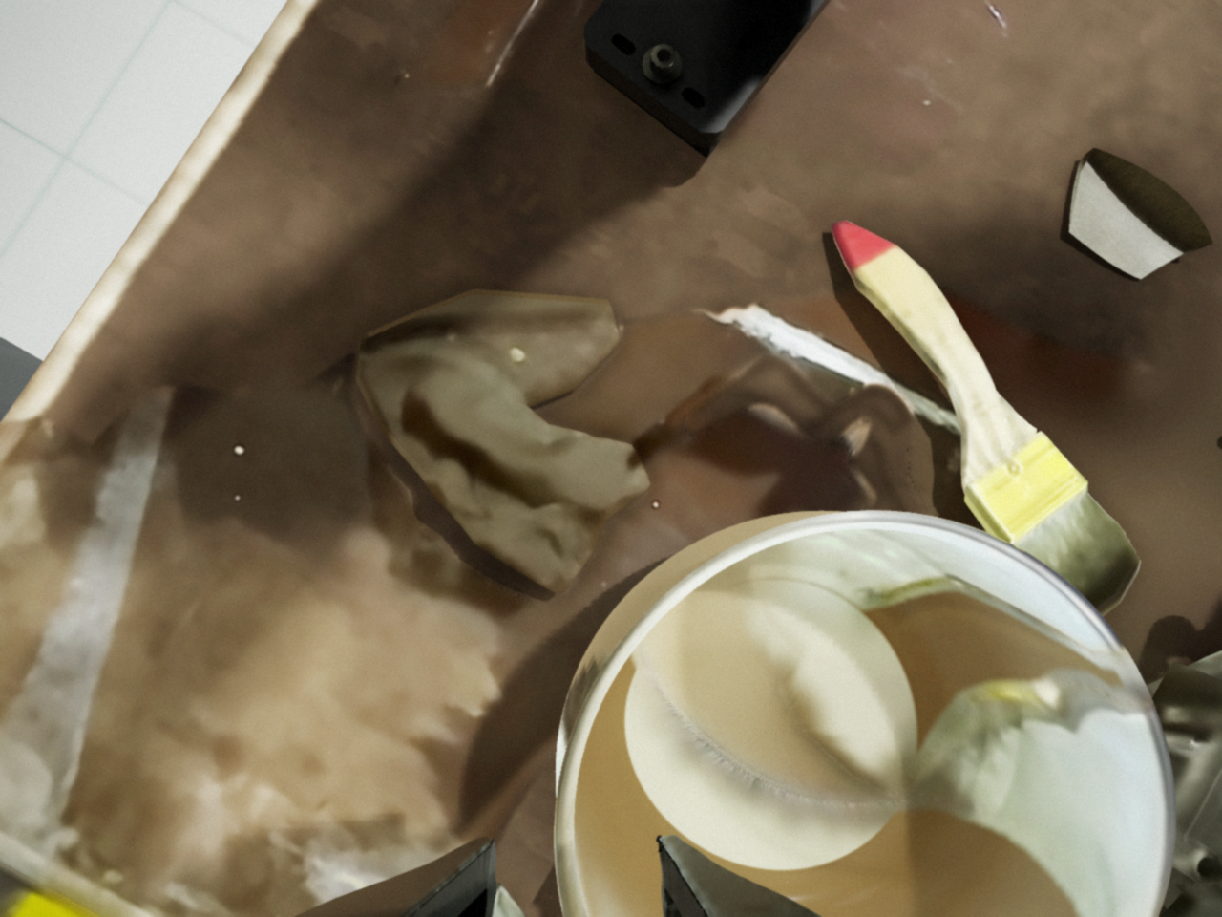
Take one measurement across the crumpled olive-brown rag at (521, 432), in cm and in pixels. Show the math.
Actual span ≈ 12.5 cm
Edges: (462, 293), (580, 570)
Span in pixels = √((580 - 462)² + (570 - 293)²) = 301 px
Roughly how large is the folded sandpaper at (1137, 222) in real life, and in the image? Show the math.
Actual span ≈ 5.9 cm
Edges: (1074, 180), (1184, 253)
Span in pixels = √((1184 - 1074)² + (253 - 180)²) = 132 px
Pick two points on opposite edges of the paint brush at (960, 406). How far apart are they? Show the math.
Actual span ≈ 19.3 cm
Edges: (835, 244), (1114, 607)
Span in pixels = √((1114 - 835)² + (607 - 244)²) = 458 px
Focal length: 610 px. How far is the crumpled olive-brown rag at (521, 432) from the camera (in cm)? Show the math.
Distance from the camera = focal length × actual span / span in pixels = 610 × 12.5 / 301 = 25.3 cm
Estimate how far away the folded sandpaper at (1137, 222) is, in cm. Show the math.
Distance from the camera = focal length × actual span / span in pixels = 610 × 5.9 / 132 = 27.3 cm
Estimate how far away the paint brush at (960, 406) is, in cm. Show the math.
Distance from the camera = focal length × actual span / span in pixels = 610 × 19.3 / 458 = 25.7 cm
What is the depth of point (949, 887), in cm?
24.0
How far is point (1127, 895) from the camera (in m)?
0.18
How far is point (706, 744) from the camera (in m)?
0.26
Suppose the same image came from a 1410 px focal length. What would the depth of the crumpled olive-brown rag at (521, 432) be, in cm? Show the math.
Distance from the camera = focal length × actual span / span in pixels = 1410 × 12.5 / 301 = 58.6 cm
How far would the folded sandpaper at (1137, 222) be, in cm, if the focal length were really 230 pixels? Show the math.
Distance from the camera = focal length × actual span / span in pixels = 230 × 5.9 / 132 = 10.3 cm
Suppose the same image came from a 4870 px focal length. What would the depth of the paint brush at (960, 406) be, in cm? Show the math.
Distance from the camera = focal length × actual span / span in pixels = 4870 × 19.3 / 458 = 205.2 cm
